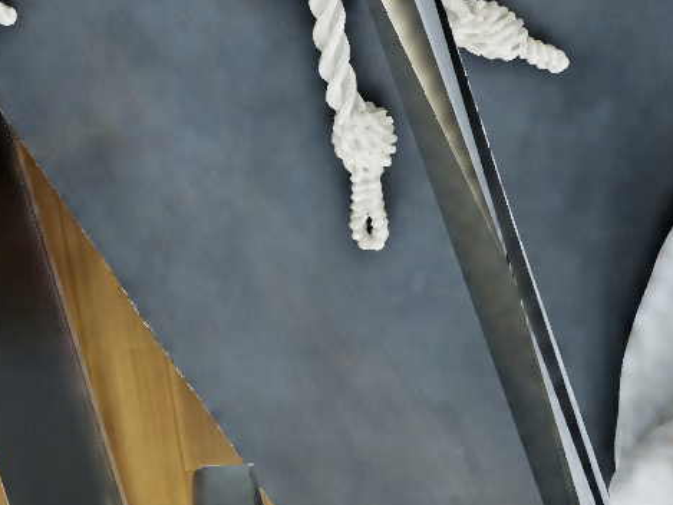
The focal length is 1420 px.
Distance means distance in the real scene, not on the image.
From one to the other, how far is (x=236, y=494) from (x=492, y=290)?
0.325 ft

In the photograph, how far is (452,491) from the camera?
22.72 inches

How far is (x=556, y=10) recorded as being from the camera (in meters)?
0.51

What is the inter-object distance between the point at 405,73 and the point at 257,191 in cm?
47.1

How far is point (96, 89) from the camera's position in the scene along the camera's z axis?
0.50 metres

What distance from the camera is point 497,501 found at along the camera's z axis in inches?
22.88

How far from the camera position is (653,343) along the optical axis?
542mm

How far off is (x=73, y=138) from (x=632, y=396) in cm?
23.1

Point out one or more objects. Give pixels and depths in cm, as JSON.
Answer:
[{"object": "white rope", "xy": [359, 149], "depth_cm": 50.2}]

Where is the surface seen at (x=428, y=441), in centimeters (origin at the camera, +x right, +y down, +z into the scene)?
(3.5, 7.3, 56.8)

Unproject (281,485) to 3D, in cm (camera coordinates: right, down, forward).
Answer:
(-2.2, 9.1, 56.7)

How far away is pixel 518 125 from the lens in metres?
0.53

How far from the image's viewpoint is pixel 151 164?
513mm

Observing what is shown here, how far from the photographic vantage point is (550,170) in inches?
21.04
